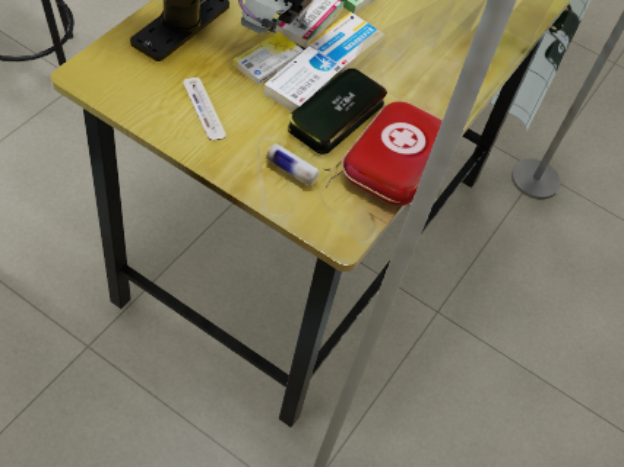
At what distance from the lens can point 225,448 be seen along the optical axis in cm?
179.4

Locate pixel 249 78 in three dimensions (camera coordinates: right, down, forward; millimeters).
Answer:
(-108, -266, 1411)

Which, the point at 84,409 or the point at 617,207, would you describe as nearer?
the point at 84,409

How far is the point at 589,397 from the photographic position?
6.495 feet

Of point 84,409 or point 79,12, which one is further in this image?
point 79,12

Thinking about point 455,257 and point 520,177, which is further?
point 520,177

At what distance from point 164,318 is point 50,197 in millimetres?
463

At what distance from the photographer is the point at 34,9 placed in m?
2.504

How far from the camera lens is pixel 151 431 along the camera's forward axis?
1.795 meters

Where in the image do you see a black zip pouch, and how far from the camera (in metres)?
[348,104], 1.363 metres

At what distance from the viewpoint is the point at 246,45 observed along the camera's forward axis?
1457 mm

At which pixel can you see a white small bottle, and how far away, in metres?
(304, 172), 1.272 metres

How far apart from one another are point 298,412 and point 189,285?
0.435m

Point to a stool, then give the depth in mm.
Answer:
[66, 12], 2284 mm

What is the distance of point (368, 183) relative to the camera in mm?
1270

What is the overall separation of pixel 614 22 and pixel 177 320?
1.861m

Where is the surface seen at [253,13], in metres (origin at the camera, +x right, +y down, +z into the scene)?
(-0.094, -0.356, 1.333)

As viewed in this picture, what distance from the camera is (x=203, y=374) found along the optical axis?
188.8 centimetres

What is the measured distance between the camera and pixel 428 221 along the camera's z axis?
6.596 feet

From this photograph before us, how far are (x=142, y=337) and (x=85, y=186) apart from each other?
47.5 cm

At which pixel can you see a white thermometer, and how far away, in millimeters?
[208, 118], 1339 millimeters
